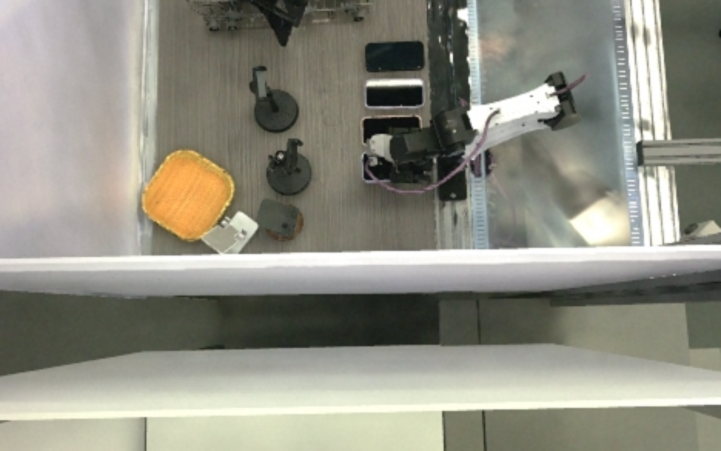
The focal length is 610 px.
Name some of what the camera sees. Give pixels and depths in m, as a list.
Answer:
- black phone (407, 54): 1.568 m
- lavender phone (385, 97): 1.553 m
- grey wire dish rack (233, 16): 1.517 m
- white phone stand (231, 231): 1.453 m
- wicker tray (190, 197): 1.533 m

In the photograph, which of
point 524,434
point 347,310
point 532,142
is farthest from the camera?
point 347,310

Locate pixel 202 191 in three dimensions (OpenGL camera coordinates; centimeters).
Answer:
(-39.8, 8.5, -153.4)

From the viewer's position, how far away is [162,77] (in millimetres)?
1581

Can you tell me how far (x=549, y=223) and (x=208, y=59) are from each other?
0.966 m

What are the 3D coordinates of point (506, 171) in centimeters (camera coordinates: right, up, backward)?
(36.5, 13.5, -153.6)

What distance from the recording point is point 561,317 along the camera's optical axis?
1478mm

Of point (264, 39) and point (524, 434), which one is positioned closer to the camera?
point (524, 434)

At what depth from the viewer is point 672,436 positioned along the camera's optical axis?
56.53 inches

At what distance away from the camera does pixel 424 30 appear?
1591 mm

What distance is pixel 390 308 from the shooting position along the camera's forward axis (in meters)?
2.243

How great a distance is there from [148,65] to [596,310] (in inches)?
51.19

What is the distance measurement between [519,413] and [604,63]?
90.5cm

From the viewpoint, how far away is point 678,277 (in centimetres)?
87.4

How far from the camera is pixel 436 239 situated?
1513 millimetres

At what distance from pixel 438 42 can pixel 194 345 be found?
138.4 centimetres

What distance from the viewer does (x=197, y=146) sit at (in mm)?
1554

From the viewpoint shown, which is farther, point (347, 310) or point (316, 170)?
point (347, 310)
